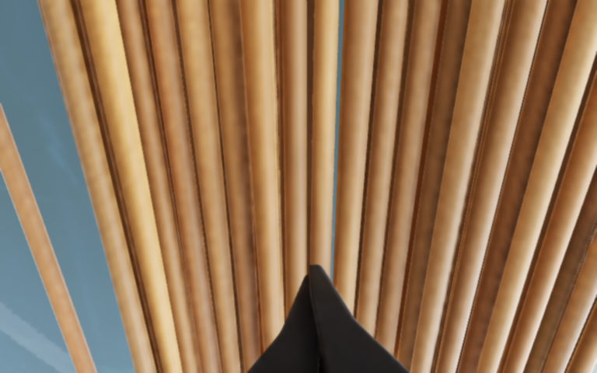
Q1. Does the end effector need a leftward or rightward shift to align with the chopstick near 61,300?
A1. left

Q2. How far in front of the tool tip does the chopstick near 61,300 sit along the approach axis, ignoring sideways offset in cm?
A2. roughly 3.7 cm

Q3. How big is the sideways gap from the hand to the thin brown rod near 385,119, and which way in cm?
A3. 1.9 cm right

Q4. How far do the fingertips need to slide left or right to match up with the spot at 513,22 in cm?
A4. 4.5 cm right

Q5. How far do the fingertips need to slide left or right to match up with the spot at 402,336 in cm?
A5. 3.3 cm right

Q6. By how much should the gripper move forward to bring its tips level with the thin brown rod near 385,119 in cm?
A6. roughly 2.3 cm

Q7. what sideways move puts the gripper in line with the spot at 126,74 in cm?
A7. 4.5 cm left

